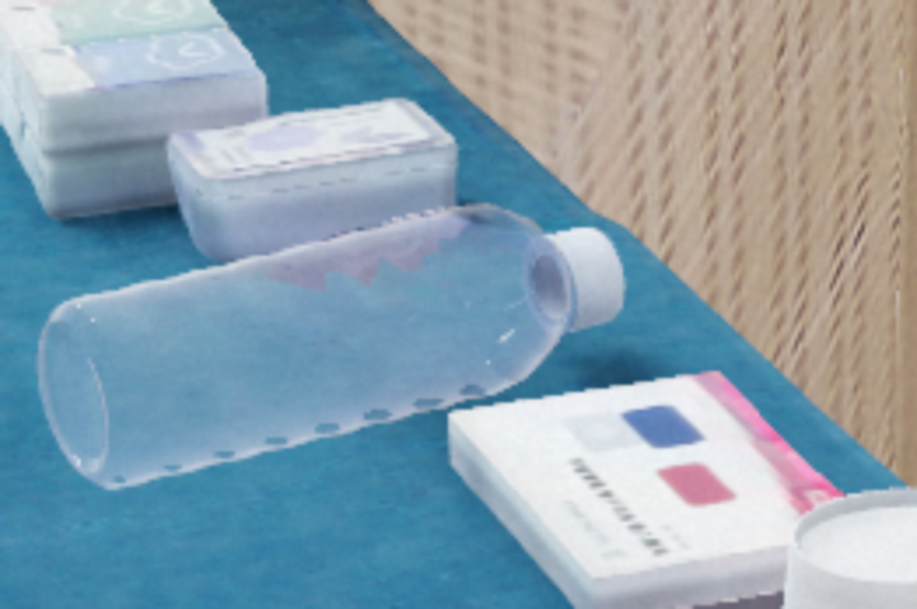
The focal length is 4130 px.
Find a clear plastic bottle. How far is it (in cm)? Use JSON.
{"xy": [117, 355], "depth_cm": 118.3}
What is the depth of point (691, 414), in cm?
122.0
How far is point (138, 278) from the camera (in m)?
1.375
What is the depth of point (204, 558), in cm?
117.2
